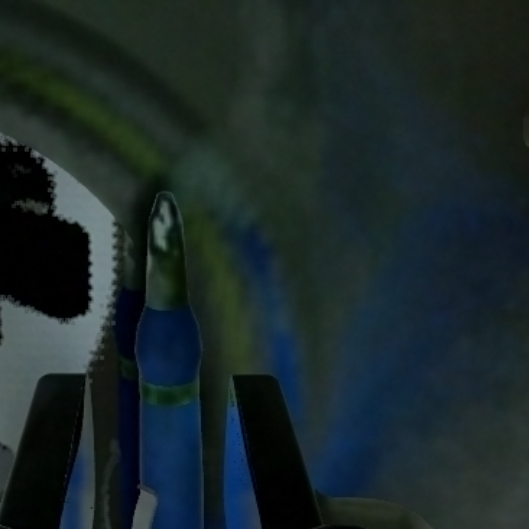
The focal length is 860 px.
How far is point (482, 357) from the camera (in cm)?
10.9
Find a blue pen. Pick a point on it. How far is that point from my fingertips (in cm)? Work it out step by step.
Where the fingertips would meet: pixel (157, 433), depth ≈ 12.3 cm
Blue pen: pixel (165, 343), depth ≈ 14.6 cm
Ahead = object depth − fingertip depth = 14.6 − 12.3 = 2.3 cm
Right of the fingertips ≈ 0.2 cm
Down from the fingertips ≈ -1.2 cm
Straight-line distance = √(ahead² + right² + down²) = √(2.3² + 0.2² + (-1.2)²) = 2.6 cm
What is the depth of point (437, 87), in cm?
7.1
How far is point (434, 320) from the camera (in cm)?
11.4
